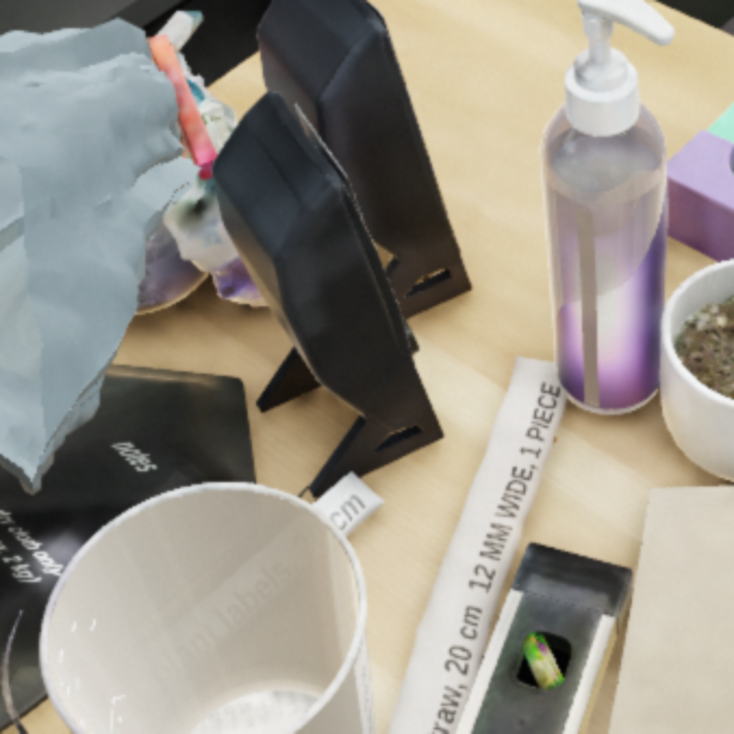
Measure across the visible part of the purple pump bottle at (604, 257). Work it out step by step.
Actual size ≈ 4.6 cm
Edges: (547, 257), (666, 257)
Size in pixels = 666 - 547 = 119 px
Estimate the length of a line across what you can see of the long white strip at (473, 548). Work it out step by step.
Actual size ≈ 2.5 cm
Edges: (451, 541), (512, 561)
Size in pixels = √((512 - 451)² + (561 - 541)²) = 64 px
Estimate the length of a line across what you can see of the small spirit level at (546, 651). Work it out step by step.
Actual size ≈ 4.4 cm
Edges: (493, 633), (605, 671)
Size in pixels = √((605 - 493)² + (671 - 633)²) = 118 px
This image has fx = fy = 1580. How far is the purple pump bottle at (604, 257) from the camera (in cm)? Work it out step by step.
Distance from the camera = focal length × actual size / size in pixels = 1580 × 4.6 / 119 = 61.1 cm
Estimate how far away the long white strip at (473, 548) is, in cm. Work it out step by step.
Distance from the camera = focal length × actual size / size in pixels = 1580 × 2.5 / 64 = 61.7 cm
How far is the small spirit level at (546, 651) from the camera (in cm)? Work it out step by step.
Distance from the camera = focal length × actual size / size in pixels = 1580 × 4.4 / 118 = 58.9 cm
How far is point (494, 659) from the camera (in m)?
0.58
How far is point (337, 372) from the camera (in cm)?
60.5
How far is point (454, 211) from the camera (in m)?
0.77
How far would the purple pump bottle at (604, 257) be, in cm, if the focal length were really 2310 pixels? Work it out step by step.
Distance from the camera = focal length × actual size / size in pixels = 2310 × 4.6 / 119 = 89.3 cm
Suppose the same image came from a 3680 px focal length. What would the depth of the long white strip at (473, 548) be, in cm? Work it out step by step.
Distance from the camera = focal length × actual size / size in pixels = 3680 × 2.5 / 64 = 143.8 cm
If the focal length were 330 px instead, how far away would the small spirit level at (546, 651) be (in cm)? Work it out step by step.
Distance from the camera = focal length × actual size / size in pixels = 330 × 4.4 / 118 = 12.3 cm
